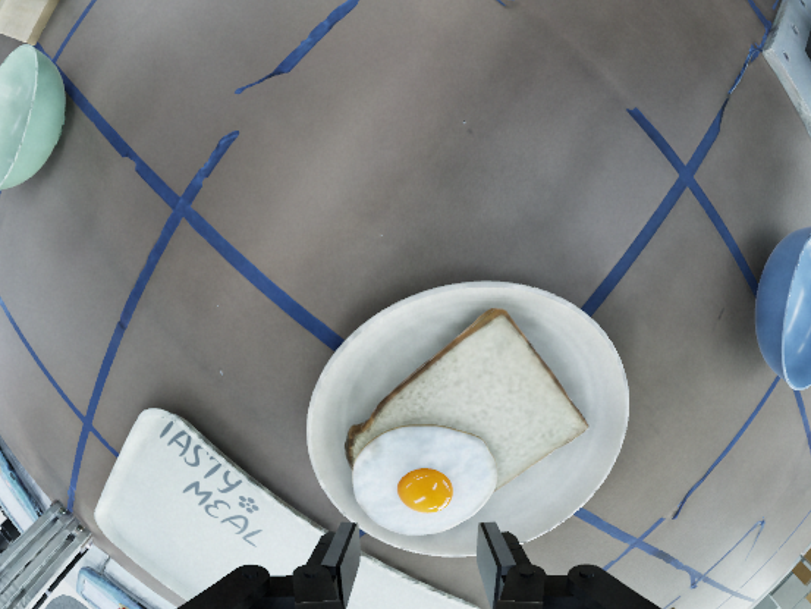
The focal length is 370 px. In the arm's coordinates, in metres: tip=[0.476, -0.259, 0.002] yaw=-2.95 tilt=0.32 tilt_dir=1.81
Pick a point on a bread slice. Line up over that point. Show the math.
Bread slice: at (467, 385)
Where the gripper would land: (416, 447)
Offset right in the image ≈ 0.029 m
Offset up in the image ≈ 0.038 m
Image right, in the arm's axes = (cos(yaw), sin(yaw)) = (cos(-2.95), sin(-2.95)) = (-0.982, -0.190)
Image up, in the arm's axes = (-sin(yaw), cos(yaw)) = (0.190, -0.982)
Move = offset right · image right + offset up · image up = 0.029 · (-0.982, -0.190) + 0.038 · (0.190, -0.982) = (-0.021, -0.043) m
Goal = tip + move = (0.476, -0.259) + (-0.021, -0.043) = (0.455, -0.302) m
Distance to move = √((-0.021)² + (-0.043)²) = 0.048 m
Lined up before the move (within 0.02 m)? 0.048 ≥ 0.02, so no
